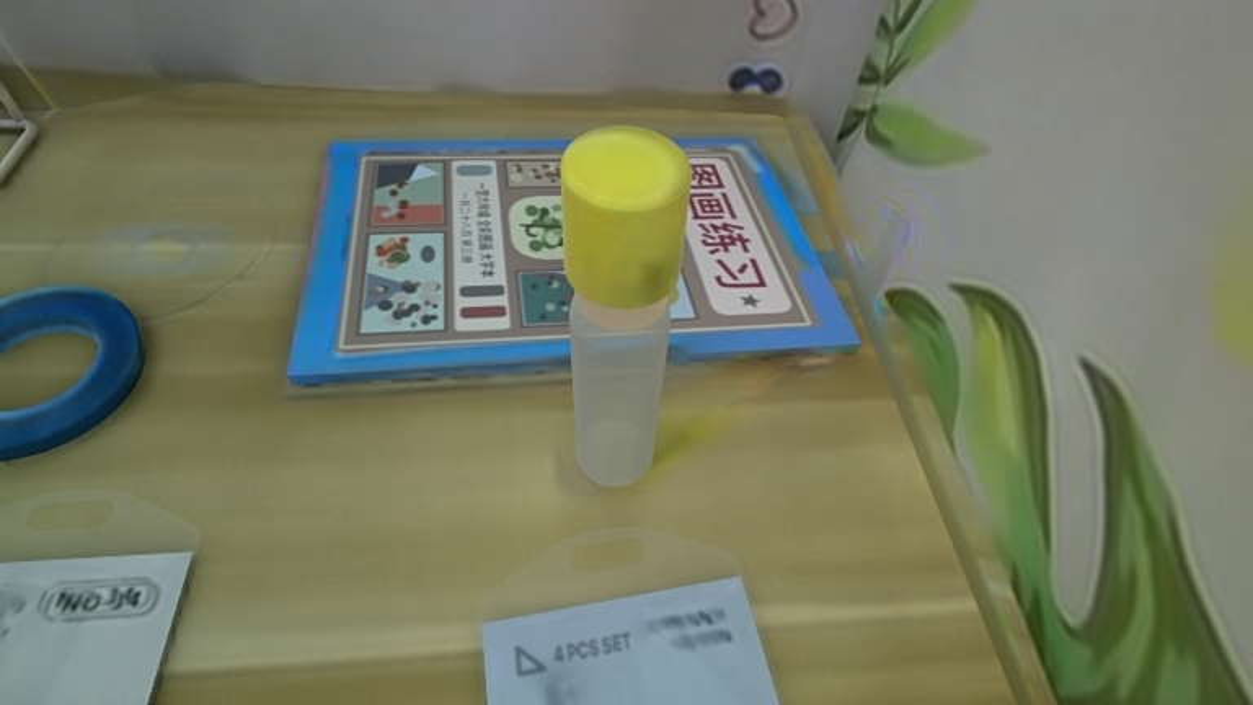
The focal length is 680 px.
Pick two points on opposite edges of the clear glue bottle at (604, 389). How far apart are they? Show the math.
Actual size ≈ 2.6 cm
Edges: (572, 387), (660, 393)
Size in the image = √((660 - 572)² + (393 - 387)²) = 88 px
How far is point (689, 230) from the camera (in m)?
0.30
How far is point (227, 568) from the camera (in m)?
0.21
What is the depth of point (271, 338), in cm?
25.8
